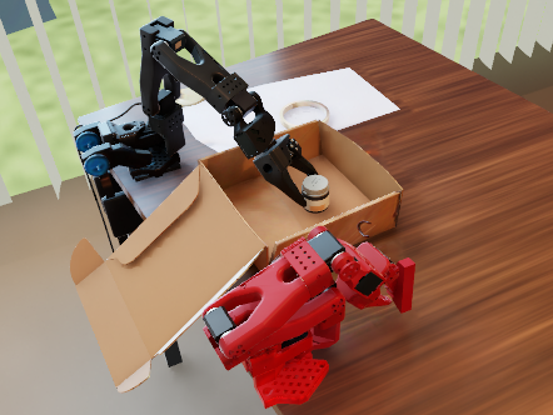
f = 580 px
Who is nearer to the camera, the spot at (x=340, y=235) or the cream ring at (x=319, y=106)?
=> Measured from the camera, the closer of the spot at (x=340, y=235) and the cream ring at (x=319, y=106) is the spot at (x=340, y=235).
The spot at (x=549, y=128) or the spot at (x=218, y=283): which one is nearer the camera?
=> The nearer to the camera, of the spot at (x=549, y=128) and the spot at (x=218, y=283), is the spot at (x=218, y=283).
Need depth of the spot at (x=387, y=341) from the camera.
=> The image puts the spot at (x=387, y=341) at a depth of 702 millimetres.
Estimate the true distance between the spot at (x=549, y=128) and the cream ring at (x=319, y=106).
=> Straight-line distance, the spot at (x=549, y=128) to the cream ring at (x=319, y=106): 404 millimetres.
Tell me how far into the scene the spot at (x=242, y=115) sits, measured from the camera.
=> The spot at (x=242, y=115) appears at a camera distance of 800 millimetres.
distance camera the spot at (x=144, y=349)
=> The z-distance from the camera to the spot at (x=144, y=349) is 768 millimetres.
